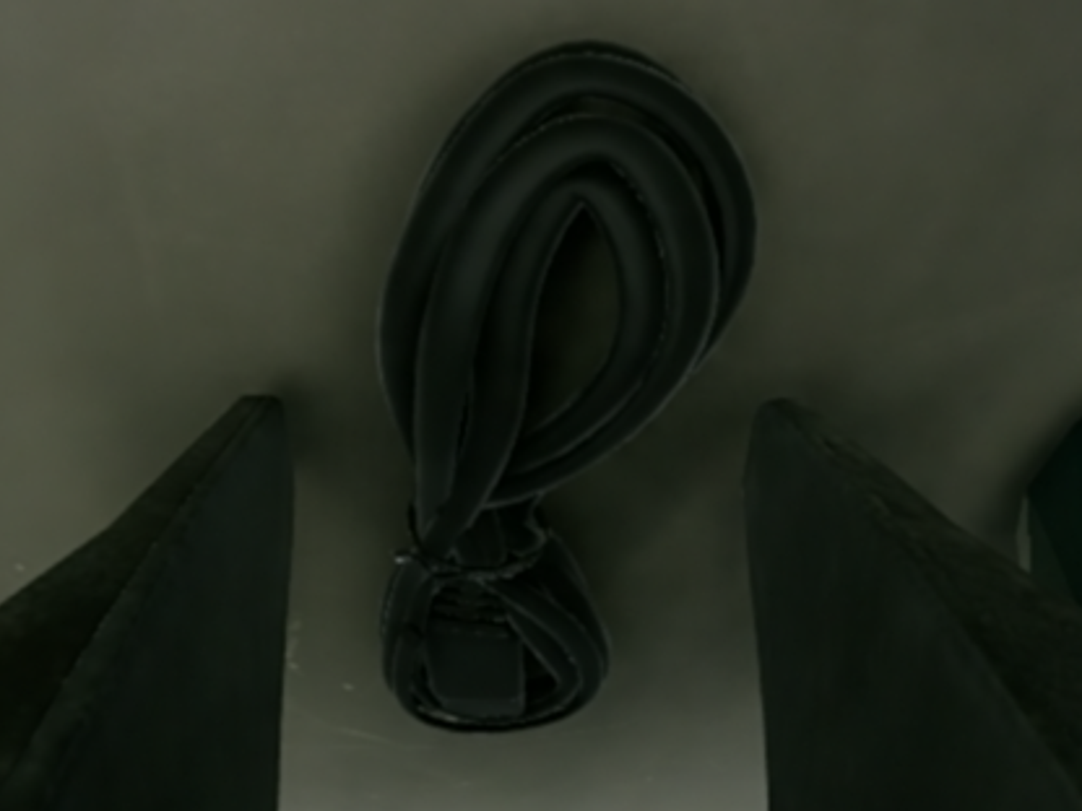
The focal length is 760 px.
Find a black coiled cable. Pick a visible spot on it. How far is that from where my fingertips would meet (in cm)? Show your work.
Where the fingertips would meet: at (525, 517), depth ≈ 8.3 cm
Black coiled cable: at (438, 380), depth ≈ 5.4 cm
Forward = object depth - fingertip depth = 5.4 - 8.3 = -2.9 cm
Right of the fingertips ≈ -0.8 cm
Down from the fingertips ≈ -1.5 cm
Total distance = √(forward² + right² + down²) = √((-2.9)² + (-0.8)² + (-1.5)²) = 3.4 cm
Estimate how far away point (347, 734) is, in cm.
15.2
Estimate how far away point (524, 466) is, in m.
0.067
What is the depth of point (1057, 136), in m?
0.058
